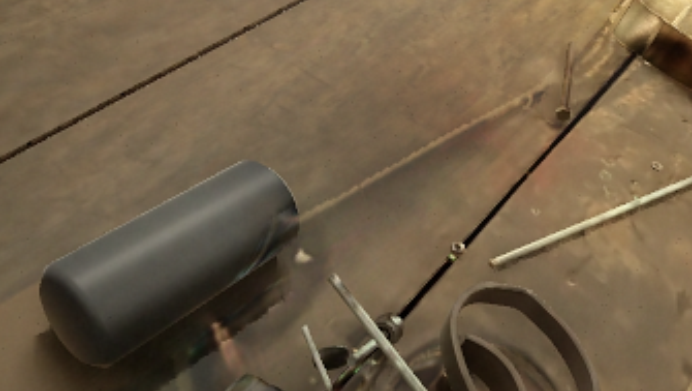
What's the camera depth reading for the thin metal rod near [412, 383] in cm? Leave out the unit.
35.3
For my depth test, please say which of point [215, 3] and point [79, 222] is the farther object.
point [215, 3]
How far does point [108, 178] lie from the point of view of this shot in cm? Leave out the unit.
44.8
Tell me the distance between the camera and point [230, 274]. [cm] Leave out the unit.
38.8
How much is the distance from the thin metal rod near [412, 383] to point [412, 265] in cm? Leave out the unit.
11.8
Could you tell me how far apart point [403, 21] and point [215, 3] really are in cm? Leave out the unit.
14.6
Let me know the depth of point [509, 176]. [cm] Leave out the unit.
53.7
